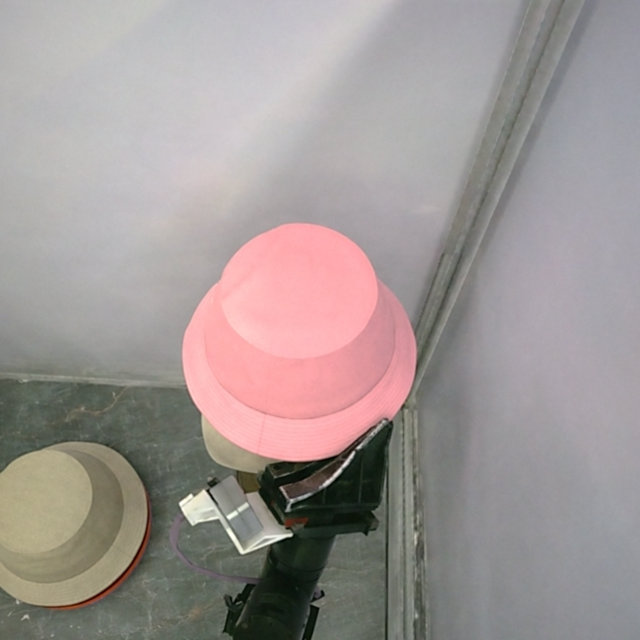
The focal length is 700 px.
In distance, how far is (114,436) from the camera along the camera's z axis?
110.3 cm

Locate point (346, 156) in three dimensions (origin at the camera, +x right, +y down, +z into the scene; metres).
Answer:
(0.027, -0.165, 0.704)

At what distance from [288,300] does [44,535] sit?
518 mm

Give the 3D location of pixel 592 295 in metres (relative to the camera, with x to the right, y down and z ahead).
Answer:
(0.192, -0.017, 0.489)

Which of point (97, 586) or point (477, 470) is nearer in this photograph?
point (477, 470)

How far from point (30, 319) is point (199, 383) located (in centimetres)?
52.4

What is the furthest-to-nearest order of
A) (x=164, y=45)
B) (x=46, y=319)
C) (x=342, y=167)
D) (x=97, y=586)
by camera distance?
(x=46, y=319) > (x=97, y=586) > (x=342, y=167) > (x=164, y=45)

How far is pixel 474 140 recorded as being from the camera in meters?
0.676

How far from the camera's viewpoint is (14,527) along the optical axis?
0.874 metres

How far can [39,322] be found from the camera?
42.19 inches

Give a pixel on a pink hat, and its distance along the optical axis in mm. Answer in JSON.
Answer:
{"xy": [354, 337], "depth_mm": 571}

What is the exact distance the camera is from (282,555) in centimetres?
64.8

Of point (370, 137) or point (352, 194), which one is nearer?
point (370, 137)

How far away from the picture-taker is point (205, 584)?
3.301 feet

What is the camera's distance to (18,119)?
67.5 centimetres

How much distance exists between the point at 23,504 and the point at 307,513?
462 mm

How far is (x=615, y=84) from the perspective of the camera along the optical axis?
466 mm

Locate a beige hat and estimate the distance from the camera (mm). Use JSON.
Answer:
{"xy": [85, 532], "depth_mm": 893}

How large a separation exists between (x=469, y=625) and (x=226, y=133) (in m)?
0.609
